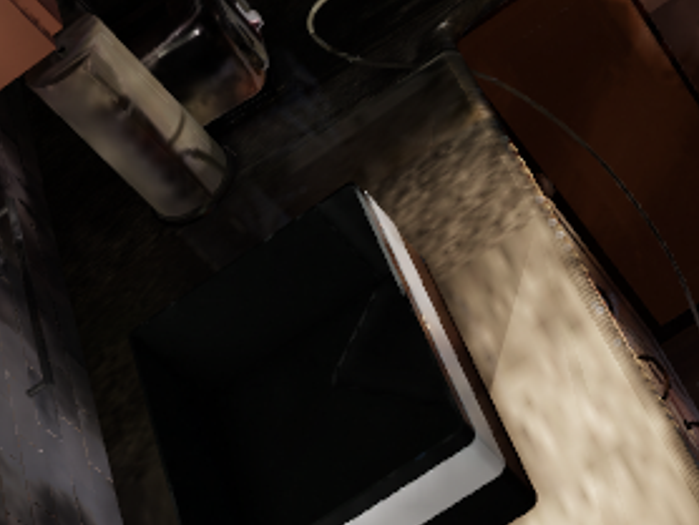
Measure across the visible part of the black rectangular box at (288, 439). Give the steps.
True span ≈ 35.7 cm
Edges: (173, 512), (460, 333)
Apparent span = √((460 − 173)² + (512 − 333)²) = 338 px
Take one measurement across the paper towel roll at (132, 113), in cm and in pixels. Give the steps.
True span ≈ 11.9 cm
Edges: (95, 151), (161, 85)
Apparent span = √((161 − 95)² + (151 − 85)²) = 93 px
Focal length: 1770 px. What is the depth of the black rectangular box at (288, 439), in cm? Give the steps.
Depth = focal length × true span / apparent span = 1770 × 35.7 / 338 = 186.9 cm
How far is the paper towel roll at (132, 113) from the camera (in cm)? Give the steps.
Depth = focal length × true span / apparent span = 1770 × 11.9 / 93 = 226.5 cm
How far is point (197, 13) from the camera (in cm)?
228.1
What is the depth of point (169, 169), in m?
2.266
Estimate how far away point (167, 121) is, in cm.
224.1
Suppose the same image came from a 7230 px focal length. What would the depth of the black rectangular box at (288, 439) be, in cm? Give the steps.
Depth = focal length × true span / apparent span = 7230 × 35.7 / 338 = 763.6 cm
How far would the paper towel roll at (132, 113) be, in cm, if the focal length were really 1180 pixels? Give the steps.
Depth = focal length × true span / apparent span = 1180 × 11.9 / 93 = 151.0 cm
